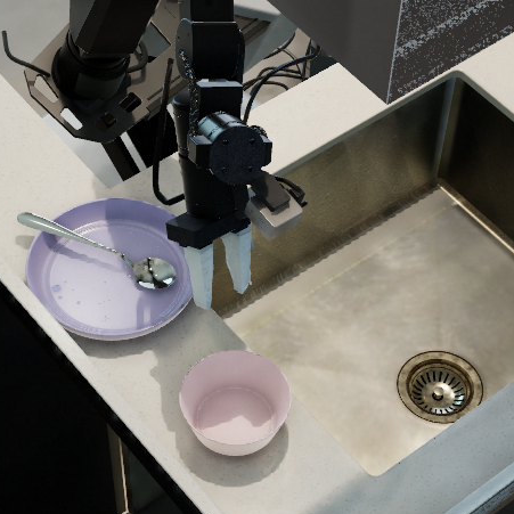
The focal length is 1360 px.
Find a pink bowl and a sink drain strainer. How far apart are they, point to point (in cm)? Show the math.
Pink bowl: pixel (218, 405), depth ~ 147.5 cm
Sink drain strainer: pixel (449, 384), depth ~ 177.8 cm
Offset in the image plane ~ 29.2 cm
Depth offset = 177.8 - 147.5 = 30.3 cm
Distance = sqrt(offset in the image plane**2 + depth offset**2) = sqrt(29.2**2 + 30.3**2) = 42.1 cm
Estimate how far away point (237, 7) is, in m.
1.868
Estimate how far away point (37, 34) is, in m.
3.056
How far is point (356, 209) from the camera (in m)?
1.863
